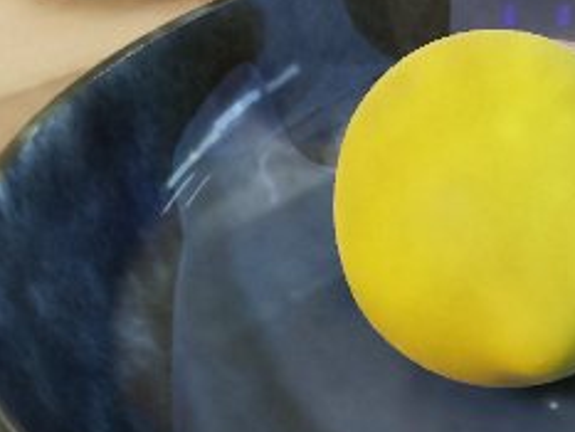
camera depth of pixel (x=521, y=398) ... 6.9 inches
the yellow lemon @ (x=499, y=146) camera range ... 5.6 inches
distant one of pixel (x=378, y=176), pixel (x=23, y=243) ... pixel (x=23, y=243)
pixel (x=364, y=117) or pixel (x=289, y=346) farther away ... pixel (x=289, y=346)
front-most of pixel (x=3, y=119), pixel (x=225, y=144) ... pixel (x=225, y=144)
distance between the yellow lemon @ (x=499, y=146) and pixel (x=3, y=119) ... 7.9 inches
